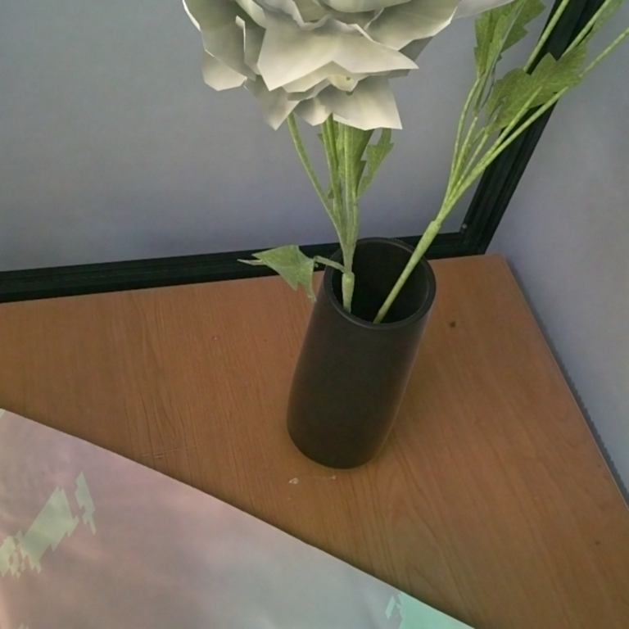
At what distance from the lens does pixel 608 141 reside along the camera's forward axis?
2.182 ft

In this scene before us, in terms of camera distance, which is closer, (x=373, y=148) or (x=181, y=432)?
(x=373, y=148)

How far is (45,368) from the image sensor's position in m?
0.667

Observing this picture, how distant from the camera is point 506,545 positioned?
627mm

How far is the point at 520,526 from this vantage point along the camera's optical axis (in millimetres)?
640

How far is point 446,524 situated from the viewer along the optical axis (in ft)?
2.071

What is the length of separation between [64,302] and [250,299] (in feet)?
0.584

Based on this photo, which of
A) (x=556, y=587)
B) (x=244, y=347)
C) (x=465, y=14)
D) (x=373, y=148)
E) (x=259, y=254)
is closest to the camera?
(x=465, y=14)

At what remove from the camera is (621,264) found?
66.6cm

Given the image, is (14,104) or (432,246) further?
(432,246)

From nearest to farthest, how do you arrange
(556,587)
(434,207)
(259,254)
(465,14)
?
1. (465,14)
2. (259,254)
3. (556,587)
4. (434,207)

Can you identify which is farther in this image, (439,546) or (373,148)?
(439,546)

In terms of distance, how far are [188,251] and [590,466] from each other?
470mm

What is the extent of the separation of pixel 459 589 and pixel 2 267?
0.552 meters

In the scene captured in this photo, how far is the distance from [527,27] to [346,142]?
0.500 metres

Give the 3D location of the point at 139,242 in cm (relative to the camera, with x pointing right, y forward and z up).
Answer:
(-18.8, 80.1, 7.7)

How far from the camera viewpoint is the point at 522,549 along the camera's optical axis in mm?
627

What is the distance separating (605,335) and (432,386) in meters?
0.168

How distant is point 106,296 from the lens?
2.374ft

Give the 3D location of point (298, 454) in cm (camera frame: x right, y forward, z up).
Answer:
(-1.4, 65.1, -12.2)

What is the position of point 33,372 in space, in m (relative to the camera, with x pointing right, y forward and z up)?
(-0.250, 0.664, -0.051)

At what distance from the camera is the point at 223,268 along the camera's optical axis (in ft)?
2.683

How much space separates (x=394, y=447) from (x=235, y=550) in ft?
0.564
